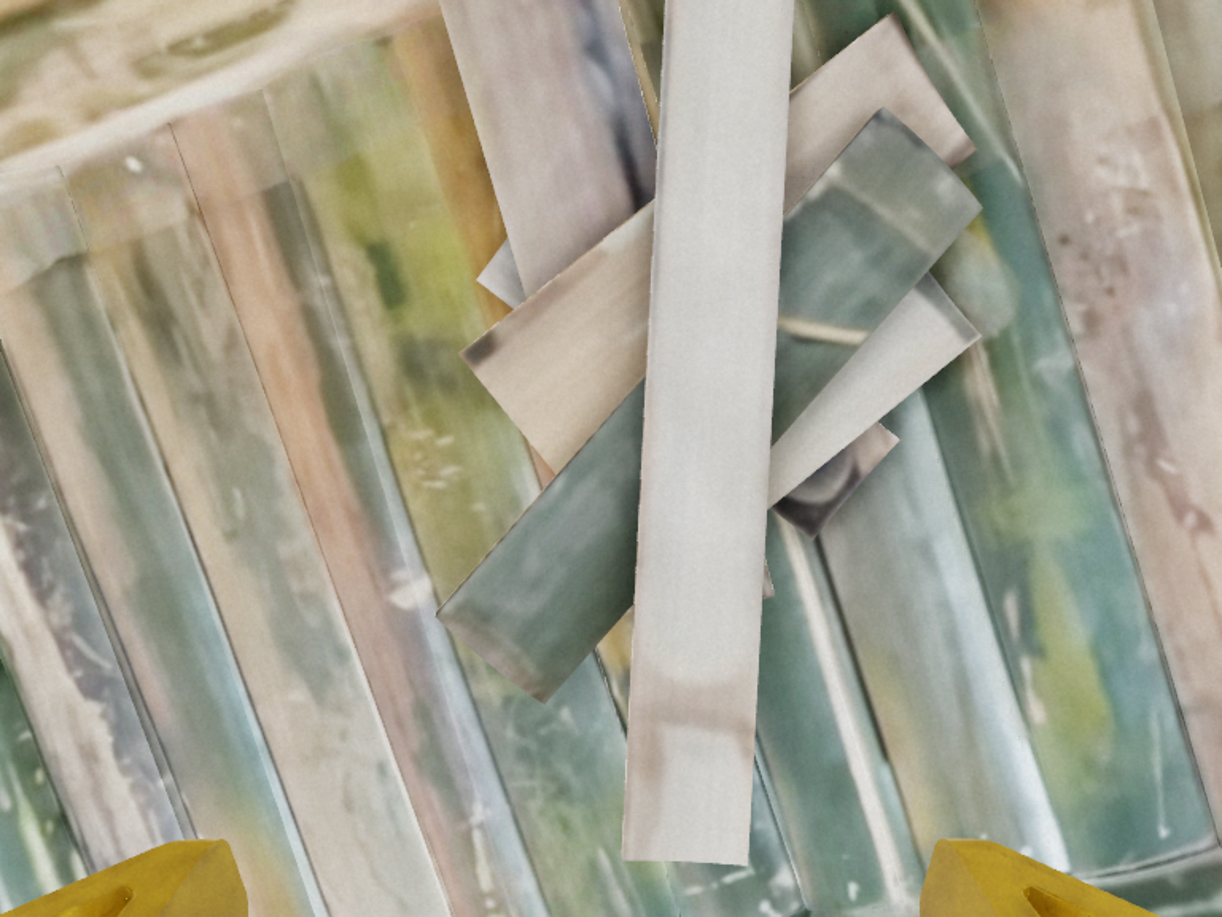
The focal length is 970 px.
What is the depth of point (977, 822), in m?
0.358
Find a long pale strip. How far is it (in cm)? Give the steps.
Location: (740, 86)
Opposite edges: (643, 427), (771, 433)
Apparent size = sqrt((771 - 643)^2 + (433 - 427)^2) = 128 px
True size: about 4.0 cm
Distance from the camera = focal length * true size / apparent size = 970 * 4.0 / 128 = 30.3 cm
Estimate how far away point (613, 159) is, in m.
0.316
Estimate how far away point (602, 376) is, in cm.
31.8
